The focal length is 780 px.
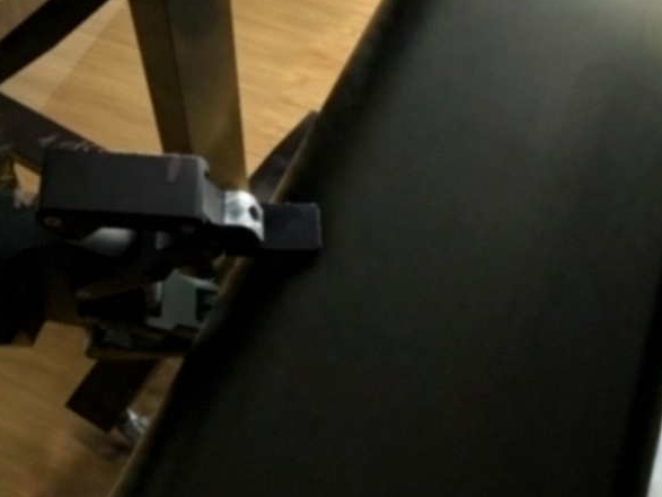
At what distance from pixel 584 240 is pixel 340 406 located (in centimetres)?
12.6

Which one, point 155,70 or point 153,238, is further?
point 155,70

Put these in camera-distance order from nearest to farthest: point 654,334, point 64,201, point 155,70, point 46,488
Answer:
point 64,201, point 654,334, point 155,70, point 46,488

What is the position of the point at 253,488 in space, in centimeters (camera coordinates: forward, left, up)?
(26.2, 2.7, -8.2)

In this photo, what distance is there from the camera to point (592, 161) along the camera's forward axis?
34.5 cm

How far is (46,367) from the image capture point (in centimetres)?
118.1

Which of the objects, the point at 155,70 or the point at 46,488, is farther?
the point at 46,488

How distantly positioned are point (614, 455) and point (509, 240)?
0.094 m

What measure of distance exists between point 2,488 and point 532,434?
1005 millimetres

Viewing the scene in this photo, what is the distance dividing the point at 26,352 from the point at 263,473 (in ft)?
3.399

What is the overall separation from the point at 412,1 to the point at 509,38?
0.053 meters

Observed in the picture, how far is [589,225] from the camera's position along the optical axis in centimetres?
32.7

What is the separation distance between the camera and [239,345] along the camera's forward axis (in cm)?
29.2

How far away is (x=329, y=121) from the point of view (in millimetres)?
360

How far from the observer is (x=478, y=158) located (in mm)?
342

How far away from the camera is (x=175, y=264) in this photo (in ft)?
0.994

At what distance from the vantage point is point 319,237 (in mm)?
309

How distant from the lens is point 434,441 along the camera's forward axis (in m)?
0.275

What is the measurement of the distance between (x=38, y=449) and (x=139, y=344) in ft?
2.761

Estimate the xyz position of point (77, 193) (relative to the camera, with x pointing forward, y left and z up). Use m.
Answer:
(0.269, 0.088, 0.019)

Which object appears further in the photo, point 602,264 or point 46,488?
point 46,488

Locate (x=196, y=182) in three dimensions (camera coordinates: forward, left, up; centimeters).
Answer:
(28.2, 4.9, 2.4)

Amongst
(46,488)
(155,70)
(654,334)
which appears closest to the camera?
(654,334)
